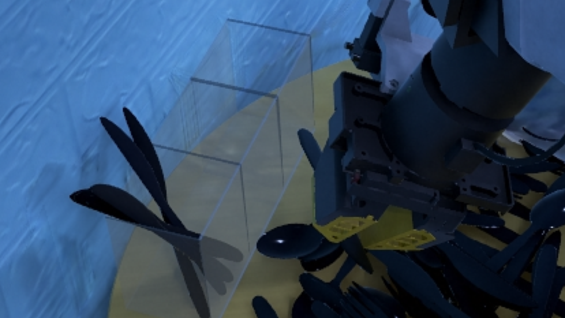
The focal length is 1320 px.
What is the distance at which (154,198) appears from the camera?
0.92 metres

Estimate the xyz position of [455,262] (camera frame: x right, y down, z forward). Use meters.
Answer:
(0.122, 0.073, 0.931)

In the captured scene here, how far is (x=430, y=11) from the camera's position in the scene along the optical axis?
2.245 feet

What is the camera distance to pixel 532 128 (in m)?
1.03

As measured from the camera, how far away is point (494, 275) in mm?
922

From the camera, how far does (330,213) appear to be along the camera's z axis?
72.0 cm

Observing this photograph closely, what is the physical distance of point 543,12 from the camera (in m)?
0.53

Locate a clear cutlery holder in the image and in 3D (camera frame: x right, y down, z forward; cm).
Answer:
(228, 187), at (-3.7, 2.0, 90.6)

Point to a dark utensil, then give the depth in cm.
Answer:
(329,296), 93.4 cm

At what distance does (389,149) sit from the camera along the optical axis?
2.283 ft

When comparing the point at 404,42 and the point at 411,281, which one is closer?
the point at 404,42

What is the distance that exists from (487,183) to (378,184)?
6.7 centimetres

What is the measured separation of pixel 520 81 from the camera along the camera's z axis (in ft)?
2.08

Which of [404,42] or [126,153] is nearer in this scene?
[404,42]

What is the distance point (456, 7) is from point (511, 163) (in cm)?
9.4

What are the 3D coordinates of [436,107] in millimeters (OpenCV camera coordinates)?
(77, -26, 663)

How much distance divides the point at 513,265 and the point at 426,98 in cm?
32.5

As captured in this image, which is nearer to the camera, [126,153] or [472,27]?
[472,27]

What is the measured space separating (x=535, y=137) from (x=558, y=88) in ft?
0.14
